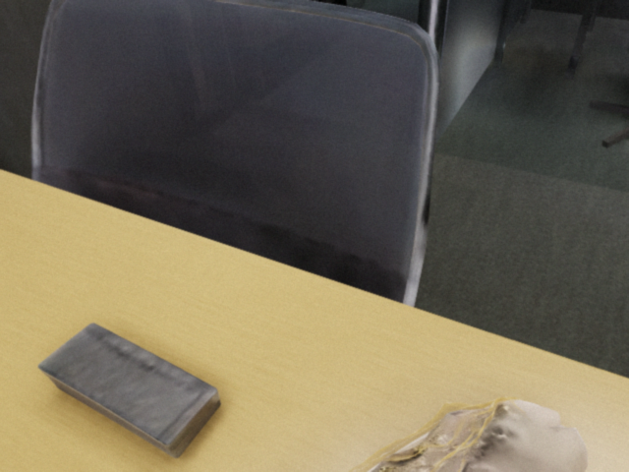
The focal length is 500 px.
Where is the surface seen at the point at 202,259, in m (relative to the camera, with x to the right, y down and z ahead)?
(-0.103, 0.021, 0.467)

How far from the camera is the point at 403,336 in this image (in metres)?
0.391

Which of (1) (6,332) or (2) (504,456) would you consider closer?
(2) (504,456)

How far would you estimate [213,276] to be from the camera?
1.478 feet

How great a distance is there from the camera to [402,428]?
33.9cm

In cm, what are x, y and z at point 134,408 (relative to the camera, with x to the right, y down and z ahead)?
(-11.7, 11.2, 32.7)

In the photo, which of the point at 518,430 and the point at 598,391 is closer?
the point at 518,430

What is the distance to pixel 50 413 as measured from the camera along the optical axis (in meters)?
0.366

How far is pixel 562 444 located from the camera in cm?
26.3

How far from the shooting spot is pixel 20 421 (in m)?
0.363

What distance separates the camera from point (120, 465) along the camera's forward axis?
33.5 cm

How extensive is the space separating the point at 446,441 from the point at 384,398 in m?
0.061

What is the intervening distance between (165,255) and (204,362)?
0.428ft

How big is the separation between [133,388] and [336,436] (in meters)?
0.140

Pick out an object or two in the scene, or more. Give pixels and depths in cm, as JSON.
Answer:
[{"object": "dark grey block", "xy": [105, 356], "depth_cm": 35.6}]

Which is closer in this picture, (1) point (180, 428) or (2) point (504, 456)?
(2) point (504, 456)

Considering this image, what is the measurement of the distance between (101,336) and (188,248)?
13.1 cm

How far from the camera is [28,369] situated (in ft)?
1.294
